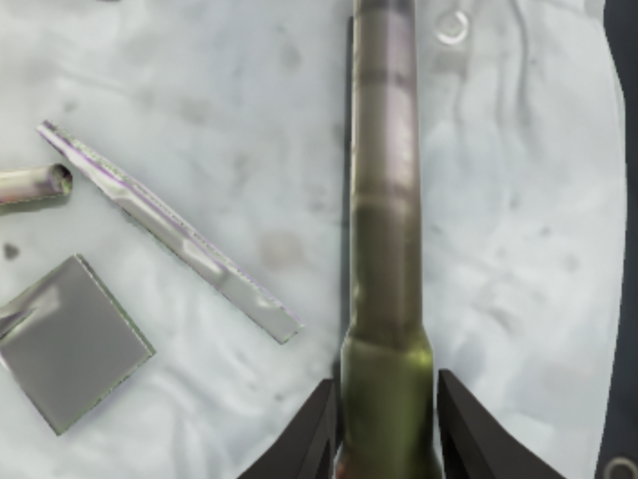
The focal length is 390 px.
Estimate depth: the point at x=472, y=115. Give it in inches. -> 4.6
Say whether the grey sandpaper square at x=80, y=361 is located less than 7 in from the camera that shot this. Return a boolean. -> true
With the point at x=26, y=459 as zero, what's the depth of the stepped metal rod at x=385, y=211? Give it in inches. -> -1.4
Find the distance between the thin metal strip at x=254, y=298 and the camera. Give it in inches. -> 4.8
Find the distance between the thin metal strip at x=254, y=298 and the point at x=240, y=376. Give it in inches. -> 1.0
